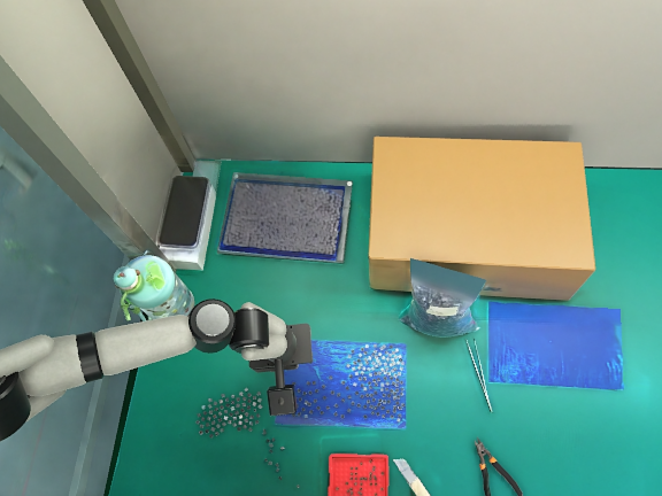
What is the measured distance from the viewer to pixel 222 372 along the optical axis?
1083 millimetres

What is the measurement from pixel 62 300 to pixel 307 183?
0.712m

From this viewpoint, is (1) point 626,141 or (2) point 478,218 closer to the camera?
(2) point 478,218

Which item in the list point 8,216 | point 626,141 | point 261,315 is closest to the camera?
point 261,315

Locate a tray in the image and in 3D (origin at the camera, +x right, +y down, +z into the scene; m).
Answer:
(316, 181), at (-0.030, -0.138, 1.231)

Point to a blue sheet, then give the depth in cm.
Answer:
(328, 354), 108.2 cm

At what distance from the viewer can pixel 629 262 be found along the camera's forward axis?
3.648 ft

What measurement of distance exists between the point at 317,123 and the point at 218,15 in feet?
0.974

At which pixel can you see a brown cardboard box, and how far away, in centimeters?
(469, 204), 101.9 centimeters

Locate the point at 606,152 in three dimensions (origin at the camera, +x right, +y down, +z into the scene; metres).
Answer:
(0.542, -0.189, 1.153)

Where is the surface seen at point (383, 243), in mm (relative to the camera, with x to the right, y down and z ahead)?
(89, -7, 1001)

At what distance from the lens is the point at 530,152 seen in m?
1.054

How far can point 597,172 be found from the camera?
47.10 inches

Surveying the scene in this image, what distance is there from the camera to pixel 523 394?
3.368ft

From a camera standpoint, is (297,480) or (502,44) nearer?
(502,44)

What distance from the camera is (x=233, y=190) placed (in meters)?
1.234

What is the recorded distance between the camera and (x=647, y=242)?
3.693 ft

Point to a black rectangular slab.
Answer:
(186, 192)

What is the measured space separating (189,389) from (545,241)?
0.677m

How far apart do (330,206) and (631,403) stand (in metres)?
0.655

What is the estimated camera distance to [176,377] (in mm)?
1086

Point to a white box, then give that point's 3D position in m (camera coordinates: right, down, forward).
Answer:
(199, 256), at (-0.254, 0.017, 1.146)
